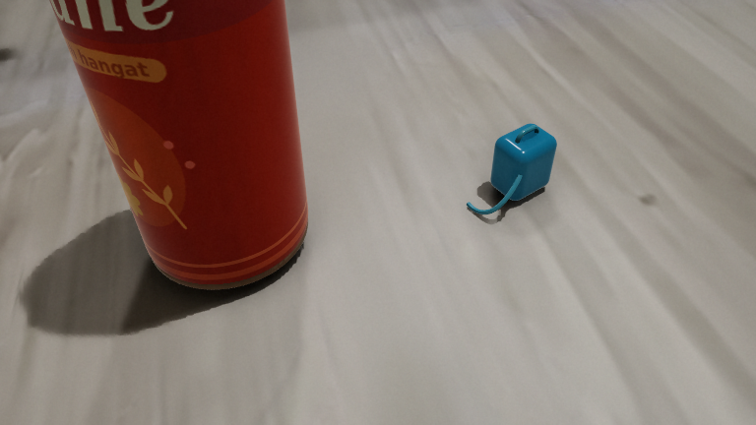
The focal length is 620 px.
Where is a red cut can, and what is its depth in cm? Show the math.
Pixel: (227, 170)
Opposite edges: (107, 148), (299, 126)
Span in pixels = √((299 − 107)² + (148 − 126)²) = 193 px
True span ≈ 5.4 cm
Depth = focal length × true span ÷ span in pixels = 620 × 5.4 ÷ 193 = 17.3 cm
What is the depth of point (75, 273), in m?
0.217
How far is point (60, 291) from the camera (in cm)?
21.2
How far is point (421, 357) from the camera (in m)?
0.189
